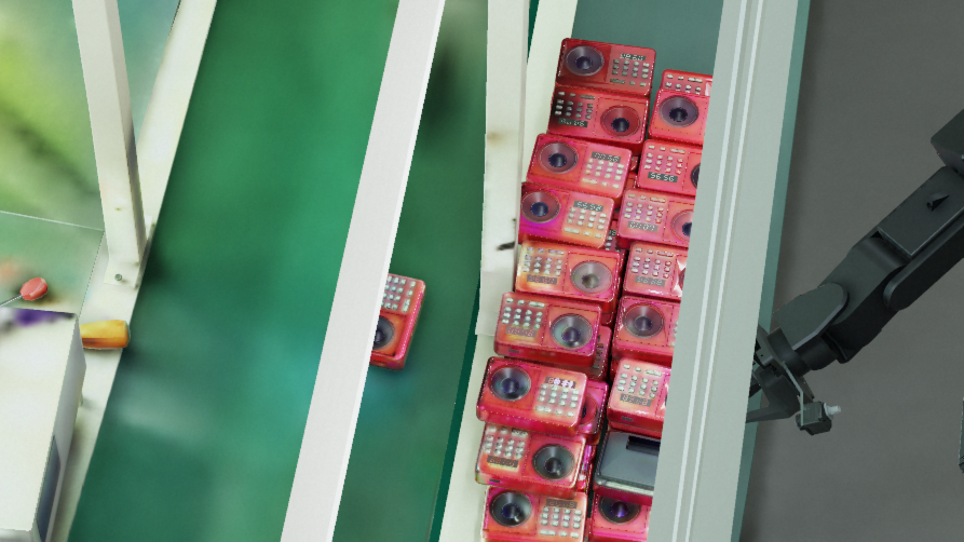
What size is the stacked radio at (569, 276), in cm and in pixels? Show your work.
Actual span ~ 11.3 cm
Endpoints: (518, 269), (618, 283)
Span in the image = sqrt((618 - 518)**2 + (283 - 269)**2) = 101 px
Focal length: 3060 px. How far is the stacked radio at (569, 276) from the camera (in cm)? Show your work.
Distance = focal length * actual span / span in the image = 3060 * 11.3 / 101 = 342.4 cm
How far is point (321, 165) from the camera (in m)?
3.69
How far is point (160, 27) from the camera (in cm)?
379.8
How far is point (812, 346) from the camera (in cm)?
319.1
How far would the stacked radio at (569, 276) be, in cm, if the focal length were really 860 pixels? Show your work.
Distance = focal length * actual span / span in the image = 860 * 11.3 / 101 = 96.2 cm
